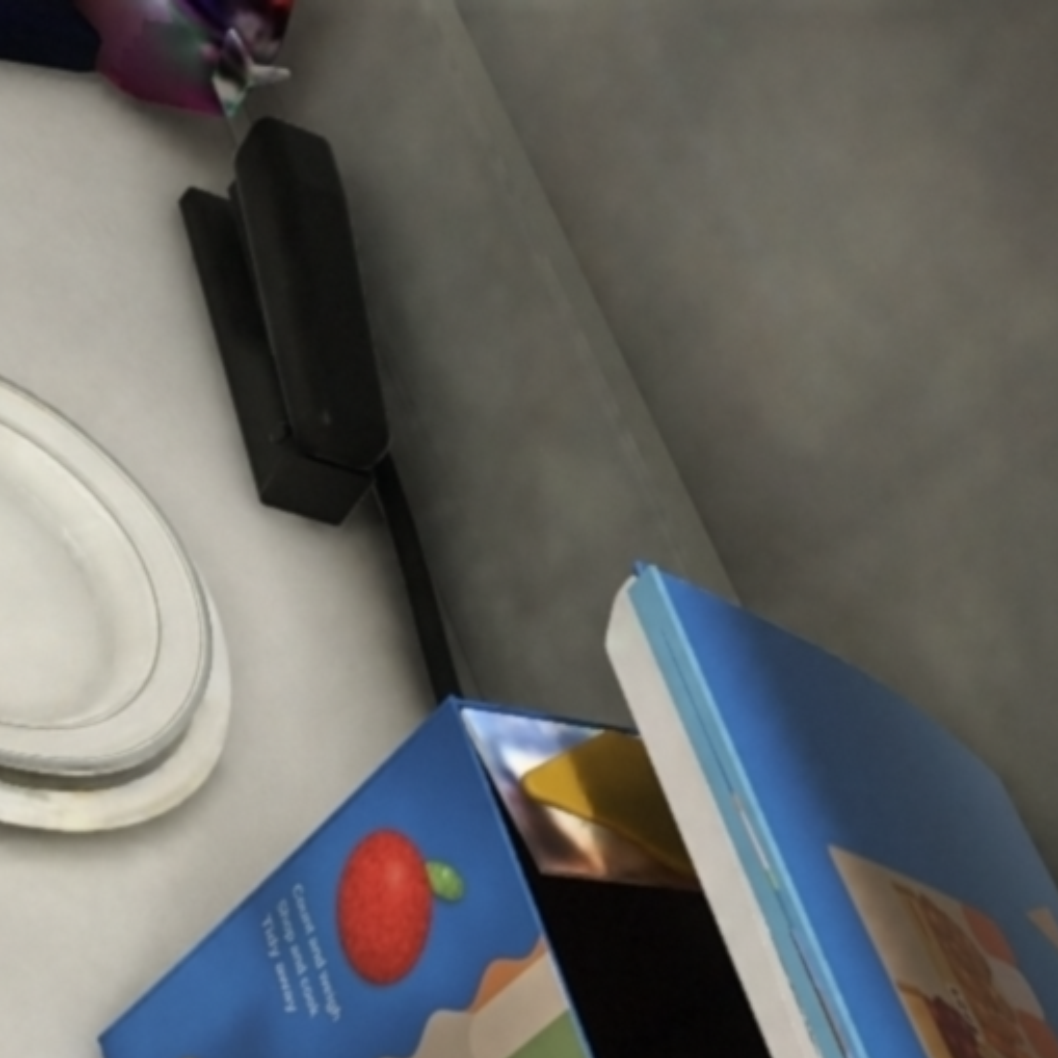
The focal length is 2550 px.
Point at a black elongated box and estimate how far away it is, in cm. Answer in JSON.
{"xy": [304, 287], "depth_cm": 87.1}
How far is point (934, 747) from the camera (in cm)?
63.0
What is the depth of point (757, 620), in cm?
57.4
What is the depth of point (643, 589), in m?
0.540
